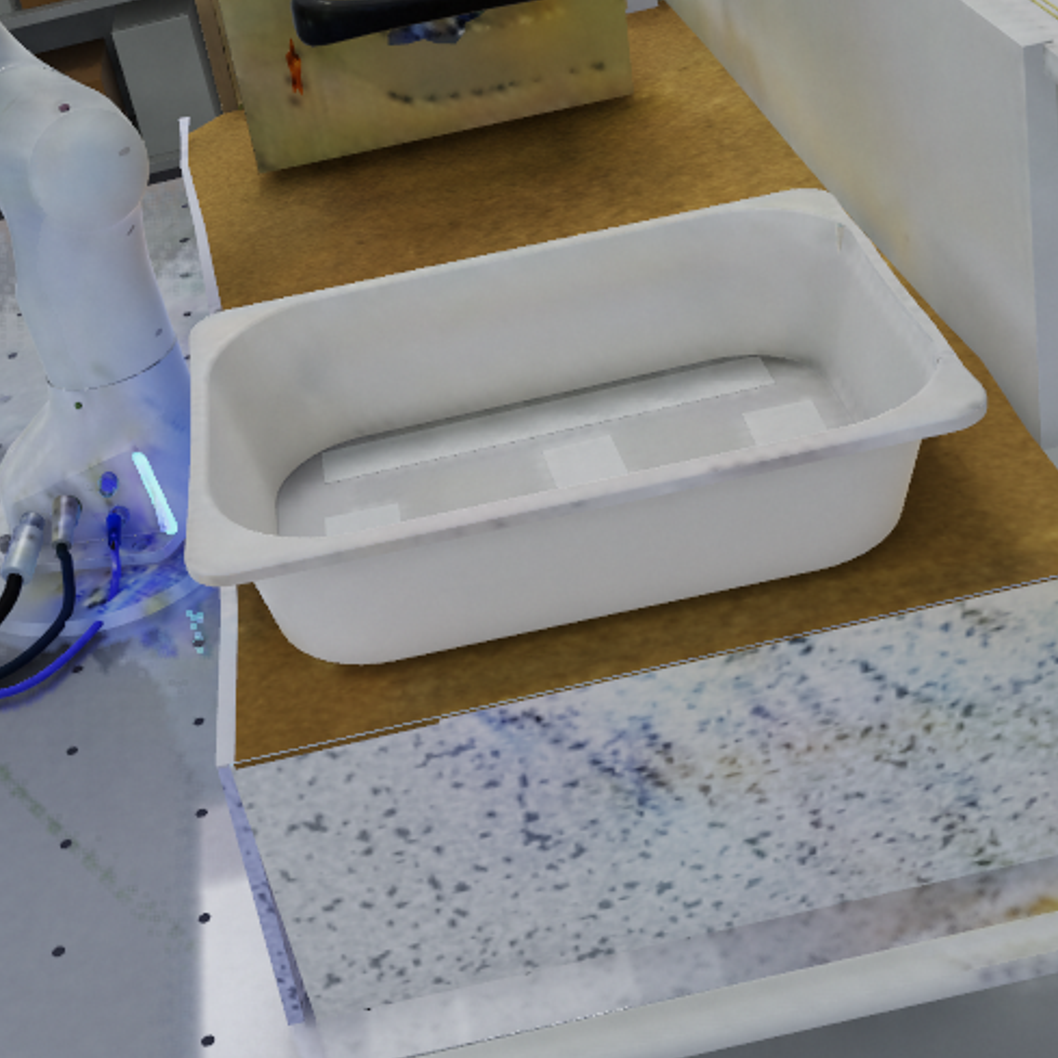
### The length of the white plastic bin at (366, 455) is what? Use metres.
about 0.41 m

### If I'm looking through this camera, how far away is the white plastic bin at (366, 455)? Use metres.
about 1.10 m

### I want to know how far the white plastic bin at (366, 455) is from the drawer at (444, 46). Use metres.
about 0.53 m

